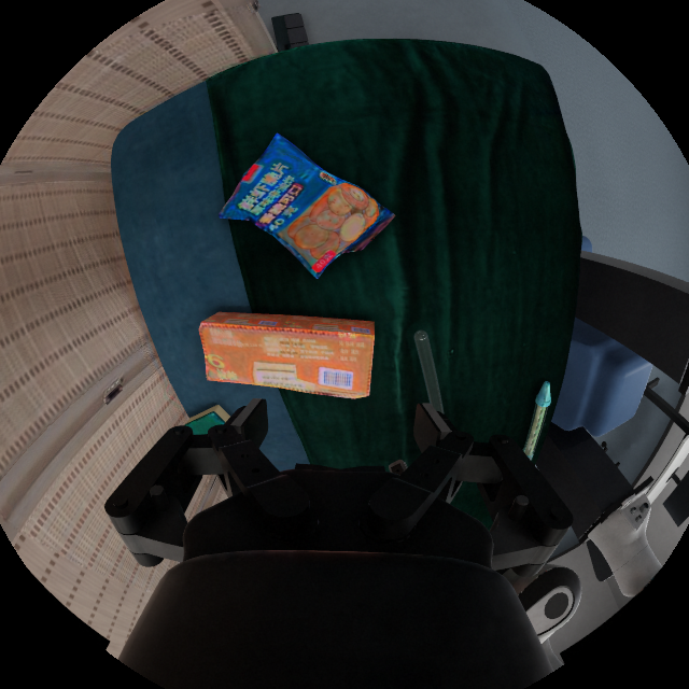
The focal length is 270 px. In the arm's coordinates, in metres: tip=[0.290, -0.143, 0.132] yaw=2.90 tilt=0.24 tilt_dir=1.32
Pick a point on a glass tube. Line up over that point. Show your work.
Glass tube: pixel (423, 337)
Where the gripper would land: (344, 310)
Error right in the picture ≈ 0.103 m
Error up in the picture ≈ -0.025 m
Picture right, in the arm's axes = (cos(yaw), sin(yaw)) = (cos(2.90), sin(2.90)) = (-0.971, 0.239)
Picture up, in the arm's axes = (-sin(yaw), cos(yaw)) = (-0.239, -0.971)
Move = error right × picture right + error up × picture up = 0.103 × (-0.971, 0.239) + (-0.025) × (-0.239, -0.971) = (-0.094, 0.049) m
Target = tip + move = (0.290, -0.143) + (-0.094, 0.049) = (0.196, -0.094) m
Length of the move = √((-0.094)² + 0.049²) = 0.106 m
Lined up before the move (within 0.02 m)? 0.106 ≥ 0.02, so no
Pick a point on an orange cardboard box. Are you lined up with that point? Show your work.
Orange cardboard box: pixel (281, 341)
Where the gripper would land: (344, 310)
Error right in the picture ≈ -0.074 m
Error up in the picture ≈ -0.026 m
Picture right, in the arm's axes = (cos(yaw), sin(yaw)) = (cos(2.90), sin(2.90)) = (-0.971, 0.239)
Picture up, in the arm's axes = (-sin(yaw), cos(yaw)) = (-0.239, -0.971)
Move = error right × picture right + error up × picture up = -0.074 × (-0.971, 0.239) + (-0.026) × (-0.239, -0.971) = (0.078, 0.008) m
Target = tip + move = (0.290, -0.143) + (0.078, 0.008) = (0.368, -0.135) m
Length of the move = √(0.078² + 0.008²) = 0.078 m
Lined up (within 0.02 m)? 0.078 ≥ 0.02, so no
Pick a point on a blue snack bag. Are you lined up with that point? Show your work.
Blue snack bag: pixel (280, 182)
Where the gripper would land: (344, 310)
Error right in the picture ≈ -0.072 m
Error up in the picture ≈ 0.155 m
Picture right, in the arm's axes = (cos(yaw), sin(yaw)) = (cos(2.90), sin(2.90)) = (-0.971, 0.239)
Picture up, in the arm's axes = (-sin(yaw), cos(yaw)) = (-0.239, -0.971)
Move = error right × picture right + error up × picture up = -0.072 × (-0.971, 0.239) + 0.155 × (-0.239, -0.971) = (0.033, -0.168) m
Target = tip + move = (0.290, -0.143) + (0.033, -0.168) = (0.323, -0.311) m
Length of the move = √(0.033² + (-0.168)²) = 0.171 m
Lined up (within 0.02 m)? 0.171 ≥ 0.02, so no
